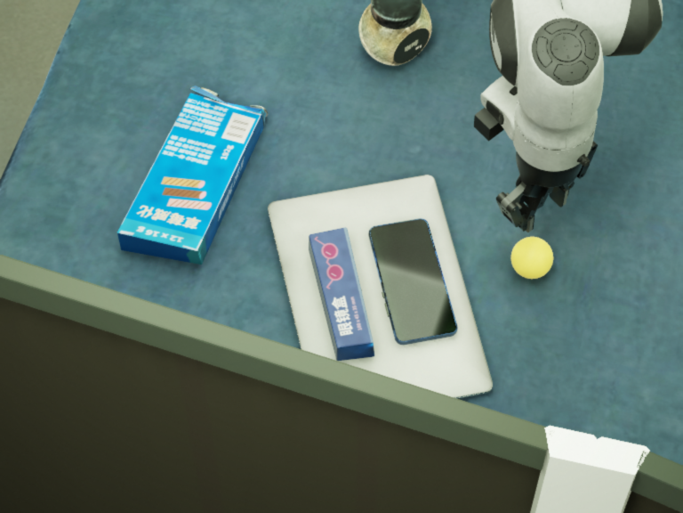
So how far away from us is the spot at pixel (613, 216) in this picture?
1: 1.1 m 2: 2.2 m
2
So how far away from us is the yellow ball at (536, 254) in this picture?
1: 1.2 m 2: 2.2 m 3: 7.5 m 4: 4.0 m
2
So how far away from us is the black smartphone at (414, 283) in this picture?
1: 4.4 m 2: 6.2 m 3: 2.2 m 4: 3.1 m
3
So how far away from us is the beige jar at (406, 46) in this picture?
1: 10.2 m 2: 6.2 m 3: 3.8 m 4: 2.3 m
4
So how far away from us is the blue cookie box at (189, 207) in this picture?
1: 3.2 m 2: 2.2 m
2
So how far away from us is the dark blue long box at (351, 327) in this picture?
1: 2.1 m 2: 4.4 m
1
In terms of distance to the camera, which is greater: the spot at pixel (456, 480) or the spot at pixel (9, 236)?
1: the spot at pixel (9, 236) 2: the spot at pixel (456, 480)
1
